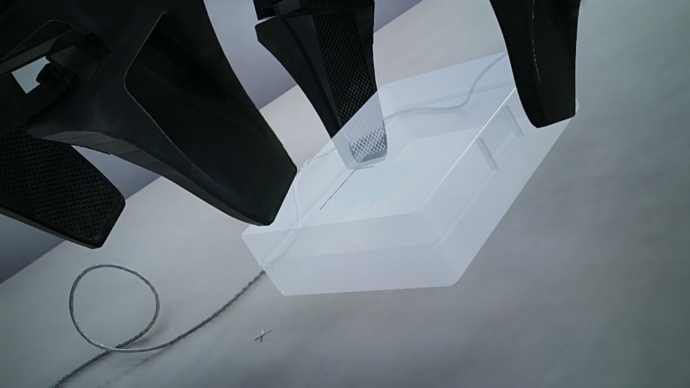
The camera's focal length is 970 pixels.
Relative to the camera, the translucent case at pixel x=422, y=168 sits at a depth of 324 mm.
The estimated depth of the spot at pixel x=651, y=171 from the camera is 415 mm.
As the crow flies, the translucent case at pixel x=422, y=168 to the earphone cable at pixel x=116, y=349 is 254 mm.
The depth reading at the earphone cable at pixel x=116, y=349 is 512 mm.
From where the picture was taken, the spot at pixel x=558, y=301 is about 367 mm away.
